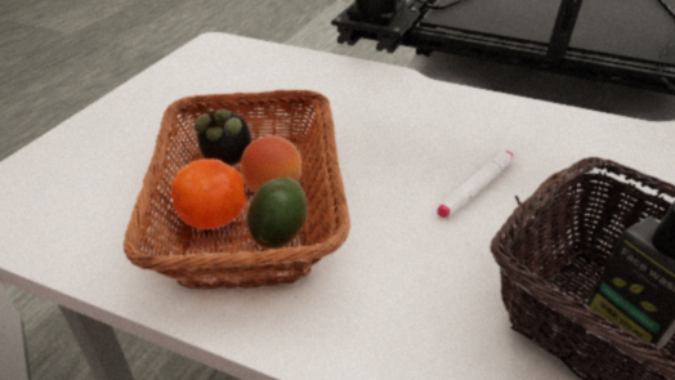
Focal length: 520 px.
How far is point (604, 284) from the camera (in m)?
0.434
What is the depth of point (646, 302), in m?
0.405
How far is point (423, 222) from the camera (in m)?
0.580
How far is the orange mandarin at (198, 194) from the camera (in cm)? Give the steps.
Physical span ≈ 7.1 cm
Endpoints: (171, 194), (244, 194)
Span in the image = 244 − 171 = 73 px
Depth = focal length × physical span ÷ span in the image = 520 × 7.1 ÷ 73 = 50.6 cm
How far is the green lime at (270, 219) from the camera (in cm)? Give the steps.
Physical span ≈ 6.7 cm
Endpoints: (252, 238), (302, 188)
Span in the image = √((302 − 252)² + (238 − 188)²) = 71 px
Depth = focal length × physical span ÷ span in the image = 520 × 6.7 ÷ 71 = 49.1 cm
